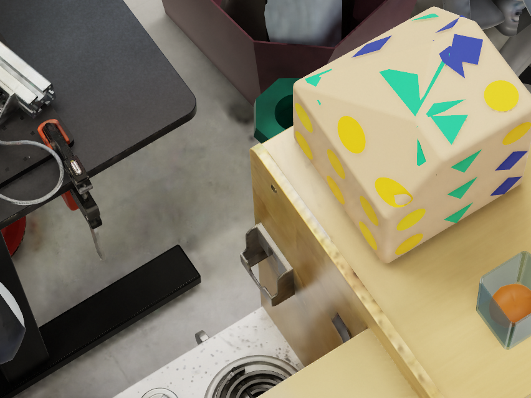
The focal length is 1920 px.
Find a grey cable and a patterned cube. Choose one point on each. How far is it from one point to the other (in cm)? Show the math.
Grey cable: pixel (16, 201), depth ≈ 228.8 cm
Patterned cube: pixel (446, 149), depth ≈ 183.1 cm
Offset across the image ≈ 50.4 cm
Depth offset = 228.8 − 183.1 = 45.7 cm
Total distance = √(offset across the image² + depth offset²) = √(50.4² + 45.7²) = 68.0 cm
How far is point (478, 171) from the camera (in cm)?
190.0
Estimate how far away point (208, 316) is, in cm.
301.7
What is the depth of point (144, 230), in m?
3.077
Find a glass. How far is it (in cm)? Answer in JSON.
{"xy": [517, 332], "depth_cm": 189.6}
